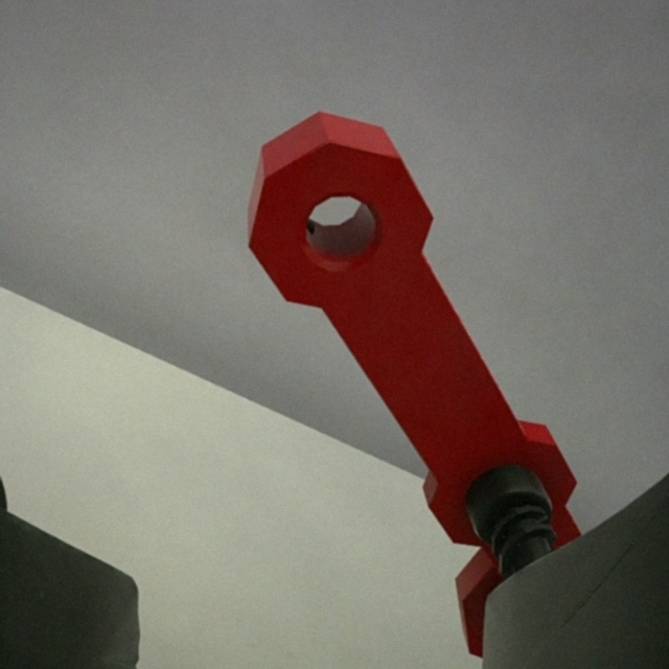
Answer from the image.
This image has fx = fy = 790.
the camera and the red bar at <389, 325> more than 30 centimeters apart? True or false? False
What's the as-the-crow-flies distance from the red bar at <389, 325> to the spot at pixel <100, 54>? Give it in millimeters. 390
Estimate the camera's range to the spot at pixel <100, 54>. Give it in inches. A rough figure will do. 18
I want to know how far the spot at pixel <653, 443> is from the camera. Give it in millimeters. 622
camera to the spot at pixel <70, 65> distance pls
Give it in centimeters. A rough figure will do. 46
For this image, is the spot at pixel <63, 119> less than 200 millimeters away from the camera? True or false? False
